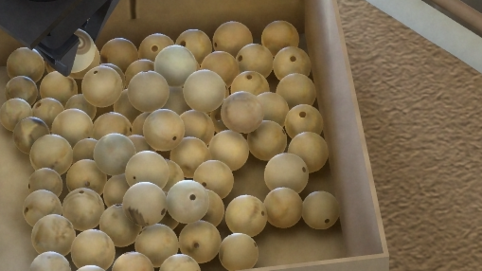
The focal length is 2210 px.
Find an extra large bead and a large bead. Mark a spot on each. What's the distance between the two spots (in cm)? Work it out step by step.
Extra large bead: pixel (164, 124), depth ≈ 154.0 cm
Large bead: pixel (235, 250), depth ≈ 148.2 cm
Difference in the image plane ≈ 9.6 cm
Depth difference = 154.0 − 148.2 = 5.8 cm
Total distance = √(difference in the image plane² + depth difference²) = √(9.6² + 5.8²) = 11.2 cm
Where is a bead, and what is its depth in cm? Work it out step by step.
Position in the image: (140, 200)
Edges: (144, 181), (144, 226)
Apparent size = 226 − 181 = 45 px
Real size ≈ 3.0 cm
Distance = focal length × real size / apparent size = 2210 × 3.0 / 45 = 147.3 cm
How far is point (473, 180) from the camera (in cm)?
157.5
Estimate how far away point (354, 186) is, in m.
1.422
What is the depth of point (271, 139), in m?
1.559
